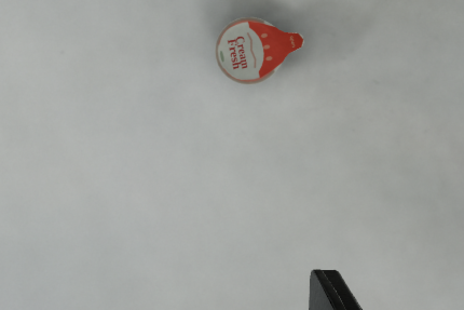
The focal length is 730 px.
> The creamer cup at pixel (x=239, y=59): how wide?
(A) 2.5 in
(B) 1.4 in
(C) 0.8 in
B
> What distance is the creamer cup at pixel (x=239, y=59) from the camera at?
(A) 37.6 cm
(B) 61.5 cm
A
